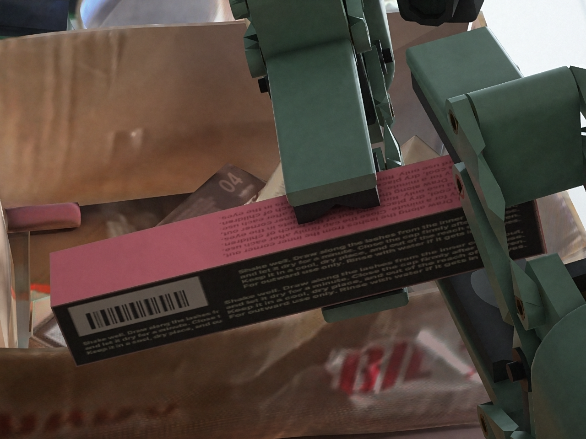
1. the pink tube at pixel (66, 211) vs point (259, 65), which is further away
The pink tube at pixel (66, 211)
2. What's the depth to point (531, 401) (centimetres)?
Approx. 50.8 cm
3. Order point (408, 258) and point (59, 154) by distance to the camera: which is closest?
Point (408, 258)
4. Which is farther out, point (107, 100) or point (344, 38)?
Point (107, 100)
